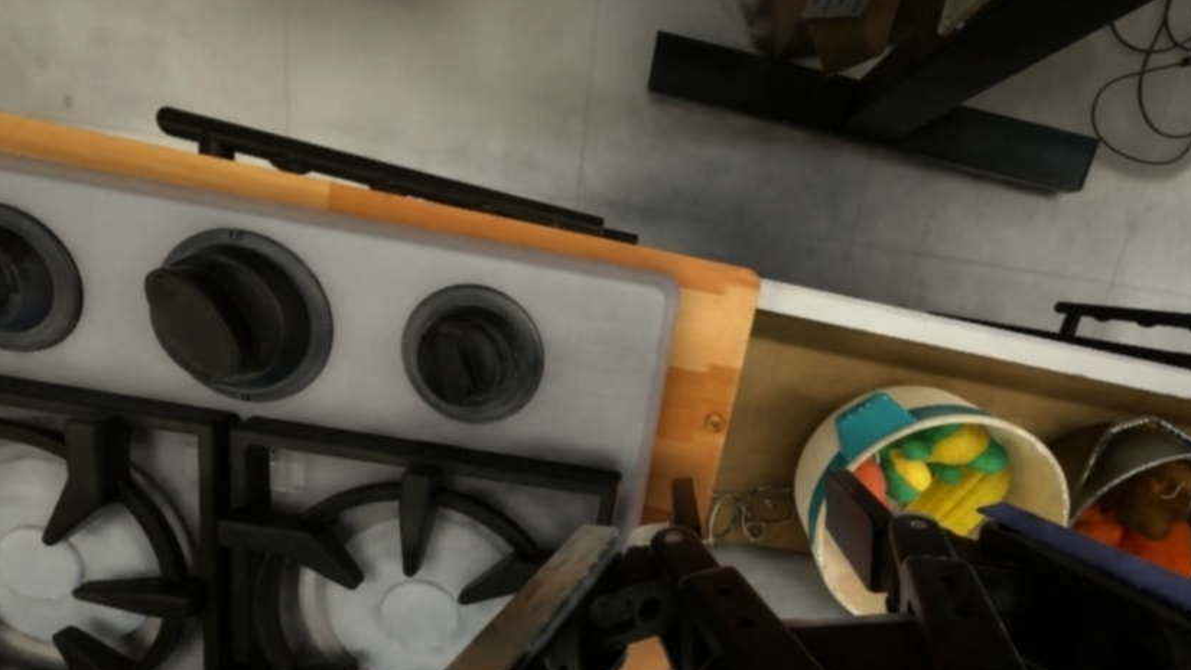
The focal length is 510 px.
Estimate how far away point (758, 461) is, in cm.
30.6
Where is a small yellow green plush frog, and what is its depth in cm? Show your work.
Location: (923, 446)
Edge pixels: (883, 475), (993, 439)
Size in pixels = √((993 - 883)² + (475 - 439)²) = 116 px
Actual size ≈ 6.0 cm
Distance = focal length · actual size / size in pixels = 510 · 6.0 / 116 = 26.4 cm
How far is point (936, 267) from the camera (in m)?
0.76
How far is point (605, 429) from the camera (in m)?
0.19
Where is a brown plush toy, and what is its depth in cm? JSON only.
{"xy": [1171, 496], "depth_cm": 25.3}
